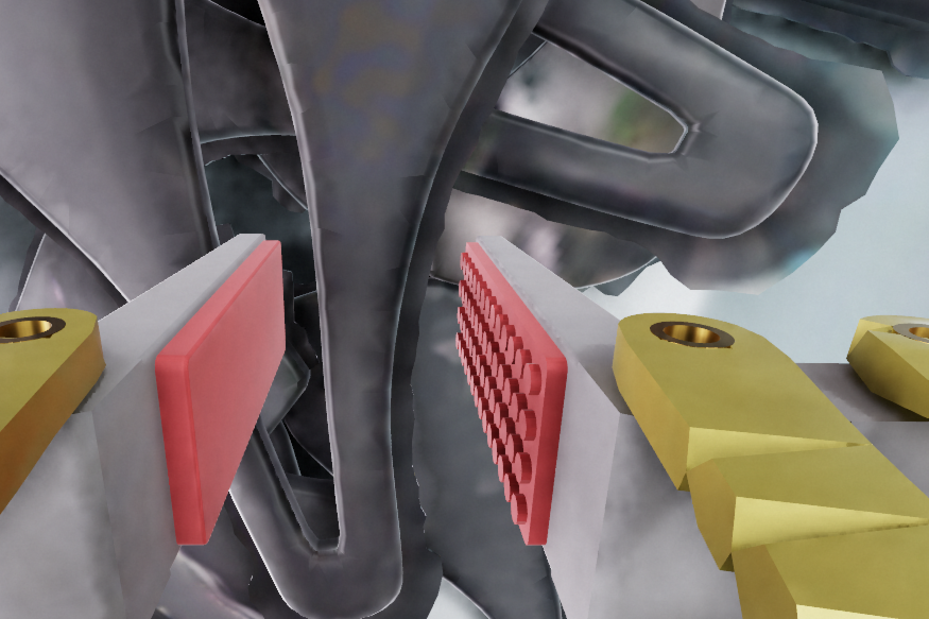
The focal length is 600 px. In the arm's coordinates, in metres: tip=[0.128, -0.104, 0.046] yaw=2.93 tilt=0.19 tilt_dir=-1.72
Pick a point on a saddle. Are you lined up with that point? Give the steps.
Saddle: pixel (758, 182)
Where the gripper would land: (372, 294)
Offset right in the image ≈ 0.075 m
Offset up in the image ≈ 0.022 m
Image right, in the arm's axes = (cos(yaw), sin(yaw)) = (cos(2.93), sin(2.93)) = (-0.978, 0.210)
Image up, in the arm's axes = (-sin(yaw), cos(yaw)) = (-0.210, -0.978)
Move = offset right * image right + offset up * image up = 0.075 * (-0.978, 0.210) + 0.022 * (-0.210, -0.978) = (-0.078, -0.006) m
Target = tip + move = (0.128, -0.104) + (-0.078, -0.006) = (0.050, -0.110) m
Length of the move = sqrt((-0.078)^2 + (-0.006)^2) = 0.078 m
Lined up (within 0.02 m)? 0.078 >= 0.02, so no
